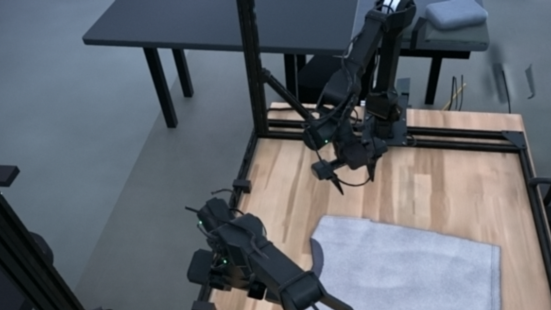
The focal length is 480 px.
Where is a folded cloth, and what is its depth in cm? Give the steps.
Position in the image: (440, 17)
Edges: (428, 18), (483, 9)
Apparent size = sqrt((483 - 428)**2 + (18 - 9)**2) = 56 px
True size ~ 20.3 cm
Distance = focal length * true size / apparent size = 480 * 20.3 / 56 = 174.0 cm
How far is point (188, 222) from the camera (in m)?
2.23
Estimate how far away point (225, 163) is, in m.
2.49
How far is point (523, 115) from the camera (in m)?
2.60
